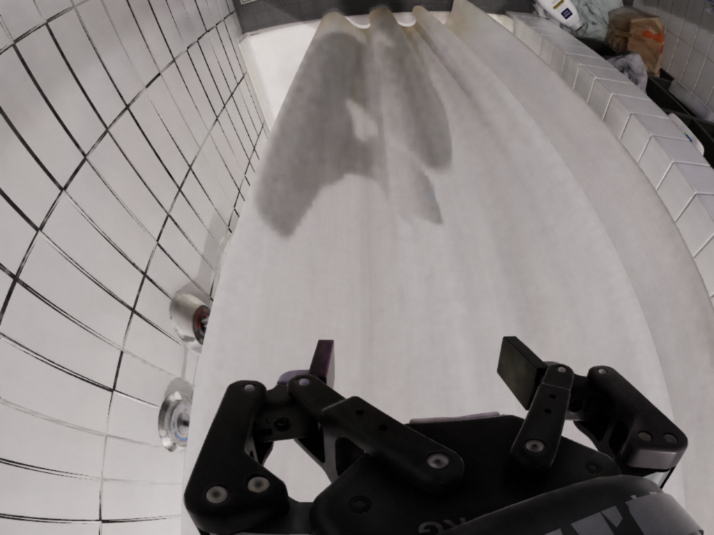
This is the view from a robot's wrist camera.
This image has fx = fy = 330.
<question>At what distance from the camera does the point at 465,287 appear, in centimetres?</question>
<answer>About 27.0 cm.</answer>
<question>In three-dimensional space, how far apart are the point at 218,88 and the point at 542,61, in centimetres?</question>
<answer>About 83.5 cm.</answer>
<question>How far is the point at 687,265 from me, looking through this camera, in centimetres?</question>
<answer>About 24.6 cm.</answer>
<question>Checking: how far is the point at 199,9 from my camera right now, in centimetres?</question>
<answer>About 62.3 cm.</answer>
<question>Please determine whether the point at 324,115 is closer to the camera than the point at 218,88. True or false?</question>
<answer>True.</answer>
